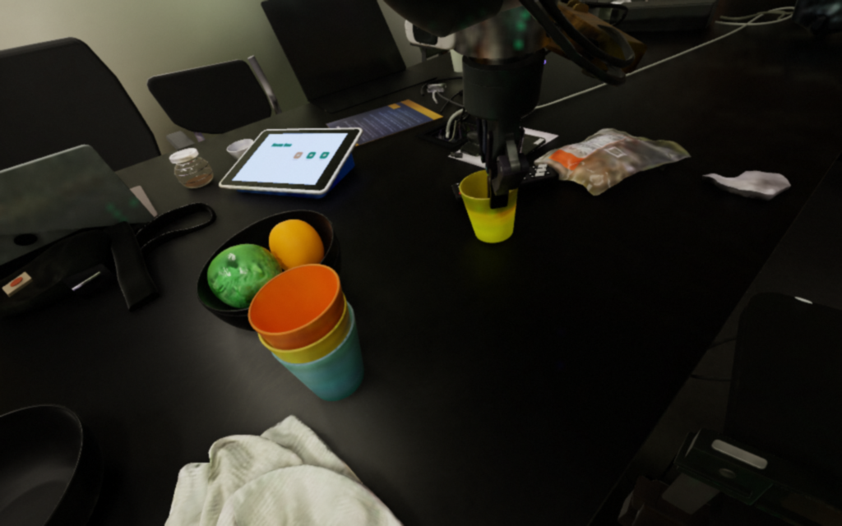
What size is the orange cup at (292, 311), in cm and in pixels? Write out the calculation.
Physical span ≈ 7.7 cm
Edges: (265, 339), (334, 270)
Span in pixels = √((334 - 265)² + (339 - 270)²) = 98 px
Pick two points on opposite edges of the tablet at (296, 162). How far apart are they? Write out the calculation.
Physical span ≈ 25.8 cm
Edges: (234, 164), (354, 162)
Span in pixels = √((354 - 234)² + (164 - 162)²) = 120 px
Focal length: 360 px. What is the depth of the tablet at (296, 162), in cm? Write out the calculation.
Depth = focal length × physical span / span in pixels = 360 × 25.8 / 120 = 77.4 cm
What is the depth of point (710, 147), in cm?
62.9
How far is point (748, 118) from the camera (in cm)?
69.0
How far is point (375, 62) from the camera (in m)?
1.272
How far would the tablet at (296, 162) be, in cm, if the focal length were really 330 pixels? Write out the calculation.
Depth = focal length × physical span / span in pixels = 330 × 25.8 / 120 = 71.0 cm
